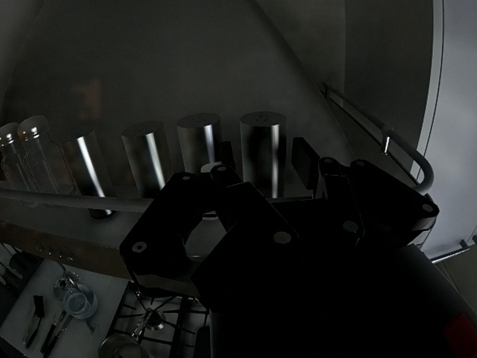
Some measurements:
Measure the sideways offset of the spice canister near (85, 158) from the jaws. Measure in m. No need to be exact. Reply in plain English.
Close to 0.14 metres left.
how far forward along the gripper's axis is the spot at (103, 12) relative to the finger tips
Measure in m. No need to be exact. Reply in plain English.
About 0.17 metres, forward only.
Which way, and how far, should the hand shift sideways to be centered on the glass shaker near (39, 166) (m)? No need to be exact. Reply in plain English.
Around 0.21 metres left.
How far is the spot at (103, 12) displaced sideways from the gripper fingers (m)? No need to be exact. Reply in plain English.
Best guess: 0.18 metres left.
